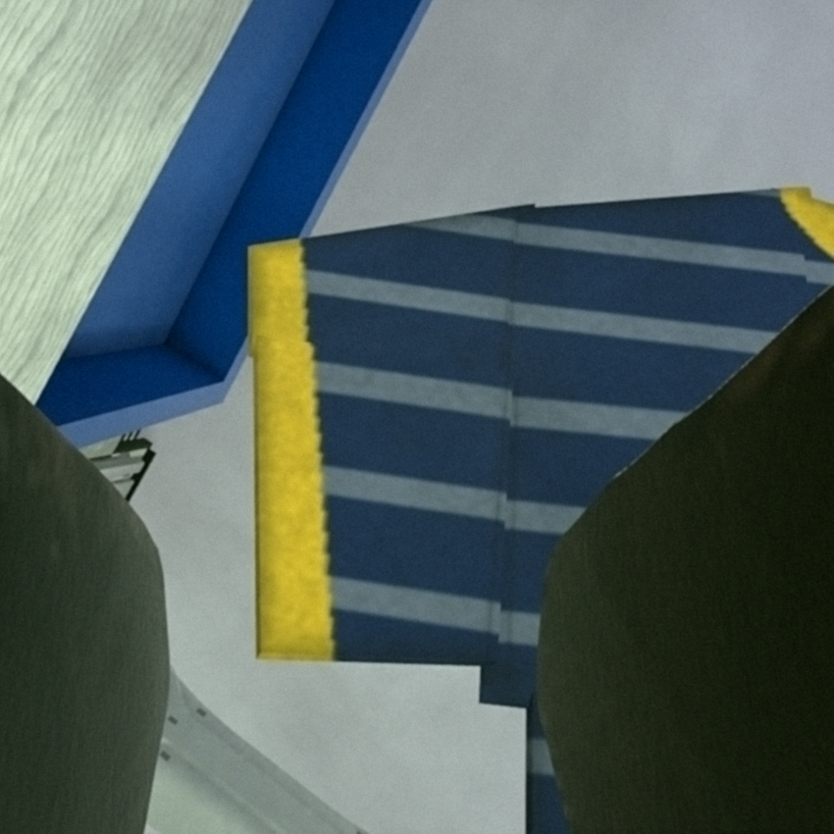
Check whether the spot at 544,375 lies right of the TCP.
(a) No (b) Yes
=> (b)
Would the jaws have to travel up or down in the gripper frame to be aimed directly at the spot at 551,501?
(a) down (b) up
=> (a)
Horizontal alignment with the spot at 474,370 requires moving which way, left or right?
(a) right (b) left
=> (a)
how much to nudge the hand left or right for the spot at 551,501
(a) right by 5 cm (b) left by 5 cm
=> (a)
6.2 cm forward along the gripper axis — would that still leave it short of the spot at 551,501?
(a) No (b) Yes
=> (b)
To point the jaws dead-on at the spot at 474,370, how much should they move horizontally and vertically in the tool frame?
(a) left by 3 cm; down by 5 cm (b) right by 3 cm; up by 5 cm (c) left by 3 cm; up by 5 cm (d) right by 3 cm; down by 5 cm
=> (d)
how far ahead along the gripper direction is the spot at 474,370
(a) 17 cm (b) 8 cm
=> (a)
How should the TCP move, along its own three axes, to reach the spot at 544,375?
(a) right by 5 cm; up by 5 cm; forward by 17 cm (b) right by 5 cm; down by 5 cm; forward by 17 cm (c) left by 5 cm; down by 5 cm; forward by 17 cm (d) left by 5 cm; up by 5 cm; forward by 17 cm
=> (b)
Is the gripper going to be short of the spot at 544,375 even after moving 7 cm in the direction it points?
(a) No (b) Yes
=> (b)
